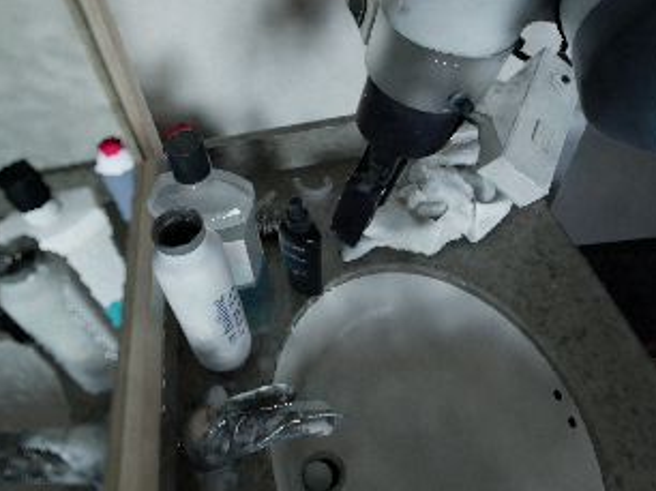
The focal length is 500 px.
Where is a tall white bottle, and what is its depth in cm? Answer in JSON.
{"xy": [213, 320], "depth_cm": 52.2}
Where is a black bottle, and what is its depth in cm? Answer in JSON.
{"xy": [309, 284], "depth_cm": 65.5}
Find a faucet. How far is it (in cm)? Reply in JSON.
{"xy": [219, 481], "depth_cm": 53.0}
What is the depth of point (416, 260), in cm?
69.8
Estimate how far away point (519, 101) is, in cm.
33.1
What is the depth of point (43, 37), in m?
0.429
